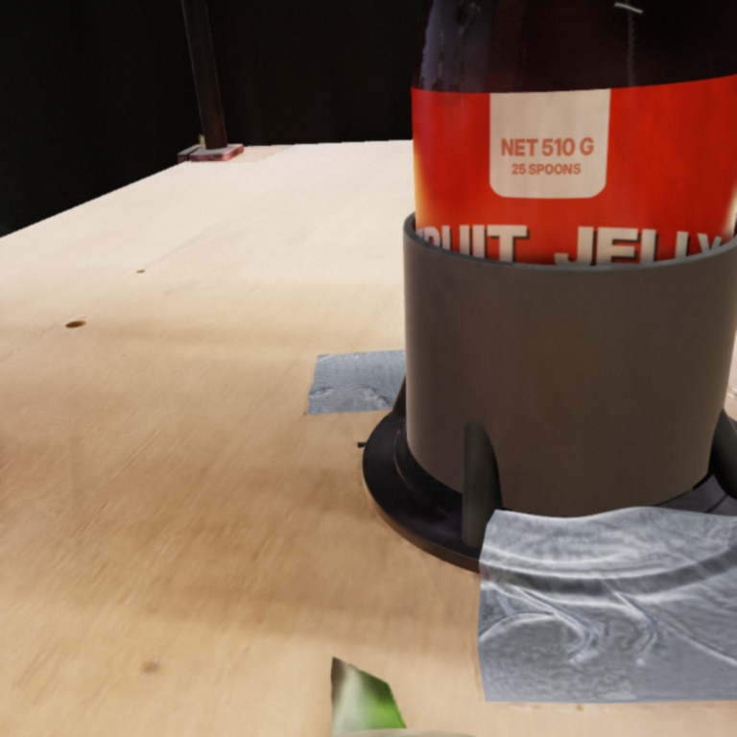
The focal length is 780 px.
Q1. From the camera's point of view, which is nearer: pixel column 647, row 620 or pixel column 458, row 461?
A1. Pixel column 647, row 620

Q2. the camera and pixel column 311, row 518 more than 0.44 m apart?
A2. Nope

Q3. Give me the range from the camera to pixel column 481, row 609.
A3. 0.162 m

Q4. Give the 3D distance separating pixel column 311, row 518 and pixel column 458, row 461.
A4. 0.041 m

